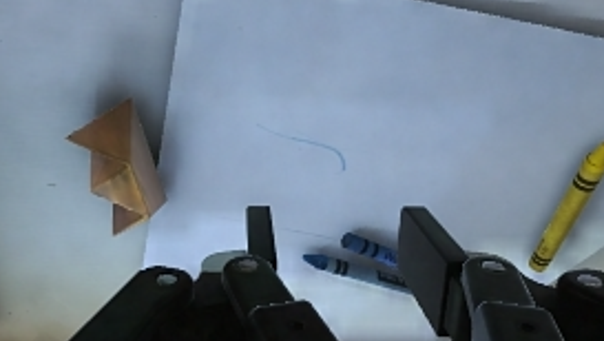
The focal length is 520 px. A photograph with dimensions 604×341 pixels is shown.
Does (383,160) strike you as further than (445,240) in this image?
Yes

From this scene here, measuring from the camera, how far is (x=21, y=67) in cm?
17.3

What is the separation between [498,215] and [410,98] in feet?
0.296

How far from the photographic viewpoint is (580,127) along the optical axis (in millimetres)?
210

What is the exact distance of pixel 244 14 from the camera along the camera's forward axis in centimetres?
16.1

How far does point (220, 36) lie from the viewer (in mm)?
167

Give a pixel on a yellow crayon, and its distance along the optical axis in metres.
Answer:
[574,193], 0.233 metres

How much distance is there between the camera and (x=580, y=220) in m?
0.258

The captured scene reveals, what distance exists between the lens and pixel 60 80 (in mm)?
179

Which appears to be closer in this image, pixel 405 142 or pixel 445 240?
pixel 445 240

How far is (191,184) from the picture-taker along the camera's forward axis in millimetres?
225

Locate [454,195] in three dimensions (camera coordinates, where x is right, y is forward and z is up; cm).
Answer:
(6.3, 24.0, -1.1)

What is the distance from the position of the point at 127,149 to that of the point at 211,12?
60 mm

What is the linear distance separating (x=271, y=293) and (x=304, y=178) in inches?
4.65

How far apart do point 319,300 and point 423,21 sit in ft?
0.633

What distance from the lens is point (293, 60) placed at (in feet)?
0.579

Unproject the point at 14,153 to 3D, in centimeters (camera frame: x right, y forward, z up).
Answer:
(-12.3, 20.7, 0.7)
